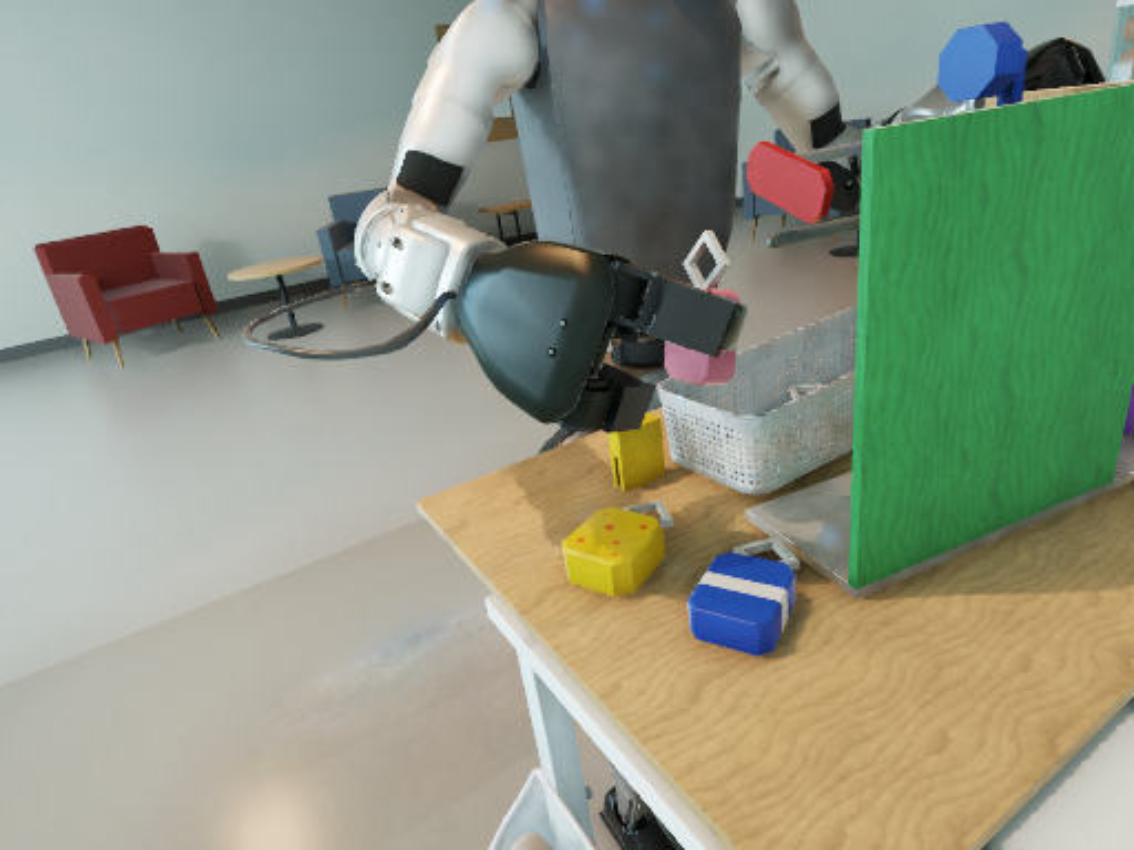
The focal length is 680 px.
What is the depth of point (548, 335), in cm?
32.1
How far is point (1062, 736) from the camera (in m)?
0.262
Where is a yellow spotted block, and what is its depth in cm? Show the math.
Location: (605, 565)
Opposite edges: (564, 559), (664, 544)
Size in the image = √((664 - 564)² + (559 - 544)²) = 101 px
Physical size ≈ 5.9 cm
Depth = focal length × physical size / size in the image = 680 × 5.9 / 101 = 39.7 cm
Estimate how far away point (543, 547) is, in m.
0.430
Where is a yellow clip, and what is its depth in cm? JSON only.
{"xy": [643, 465], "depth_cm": 48.1}
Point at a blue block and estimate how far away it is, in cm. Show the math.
Location: (718, 612)
Opposite edges: (702, 577), (792, 607)
Size in the image = √((792 - 702)² + (607 - 577)²) = 95 px
Physical size ≈ 4.6 cm
Depth = focal length × physical size / size in the image = 680 × 4.6 / 95 = 32.9 cm
